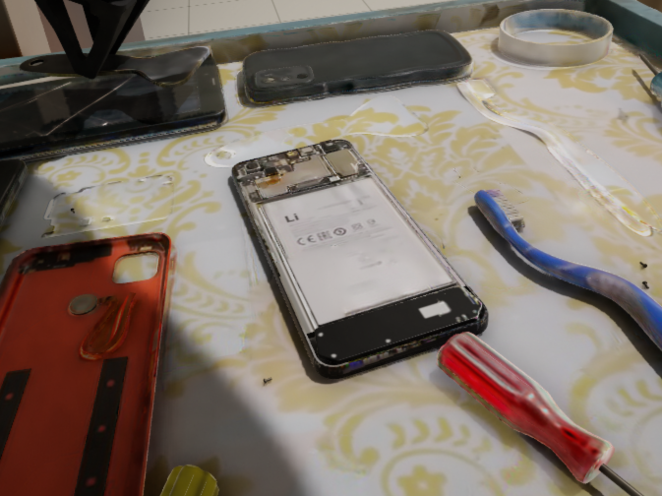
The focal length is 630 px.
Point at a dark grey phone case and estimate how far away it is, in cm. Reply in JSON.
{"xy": [405, 66], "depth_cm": 46.0}
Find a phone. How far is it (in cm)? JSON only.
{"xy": [318, 229], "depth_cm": 30.9}
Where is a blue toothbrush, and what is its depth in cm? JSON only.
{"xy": [574, 273], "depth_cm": 26.4}
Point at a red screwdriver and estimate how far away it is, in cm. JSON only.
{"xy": [496, 391], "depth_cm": 21.5}
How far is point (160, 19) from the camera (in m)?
2.232
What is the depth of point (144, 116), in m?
0.429
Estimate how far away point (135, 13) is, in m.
0.438
